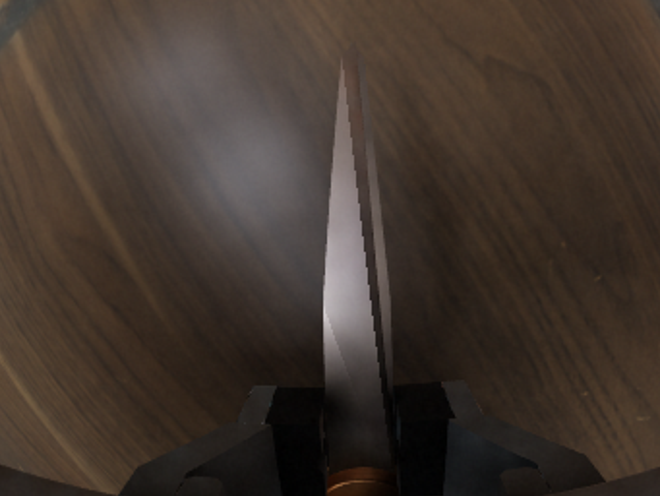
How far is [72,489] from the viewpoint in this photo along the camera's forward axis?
1.55 inches

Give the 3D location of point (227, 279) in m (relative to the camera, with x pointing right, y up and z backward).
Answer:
(-0.039, -0.012, -0.163)

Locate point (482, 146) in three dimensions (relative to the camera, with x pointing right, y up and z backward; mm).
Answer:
(54, 36, -147)

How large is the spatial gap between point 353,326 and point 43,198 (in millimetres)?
156

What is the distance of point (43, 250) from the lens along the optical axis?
0.168m

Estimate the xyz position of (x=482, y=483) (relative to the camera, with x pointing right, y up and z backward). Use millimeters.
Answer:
(24, -38, -61)

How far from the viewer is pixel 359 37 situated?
0.470 feet

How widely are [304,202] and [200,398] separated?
0.306ft

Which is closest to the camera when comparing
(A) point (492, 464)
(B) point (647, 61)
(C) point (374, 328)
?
(A) point (492, 464)

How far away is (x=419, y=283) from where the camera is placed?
158mm

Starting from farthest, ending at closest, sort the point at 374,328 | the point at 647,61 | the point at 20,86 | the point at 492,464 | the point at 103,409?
the point at 103,409
the point at 20,86
the point at 647,61
the point at 374,328
the point at 492,464

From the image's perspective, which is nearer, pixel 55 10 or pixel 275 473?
pixel 275 473

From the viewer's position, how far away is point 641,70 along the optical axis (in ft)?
0.445

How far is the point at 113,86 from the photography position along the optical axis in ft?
0.500

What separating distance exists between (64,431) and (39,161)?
0.431 feet

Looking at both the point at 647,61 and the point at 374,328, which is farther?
the point at 647,61

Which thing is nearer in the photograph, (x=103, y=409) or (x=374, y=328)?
(x=374, y=328)

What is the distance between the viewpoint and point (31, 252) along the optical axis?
0.168 m

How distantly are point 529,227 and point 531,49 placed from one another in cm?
6.7

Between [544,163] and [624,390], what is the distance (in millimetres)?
111

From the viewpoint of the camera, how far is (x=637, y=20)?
131 mm

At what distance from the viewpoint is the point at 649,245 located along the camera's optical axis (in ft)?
0.487

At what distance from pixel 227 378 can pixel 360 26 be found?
0.144 m
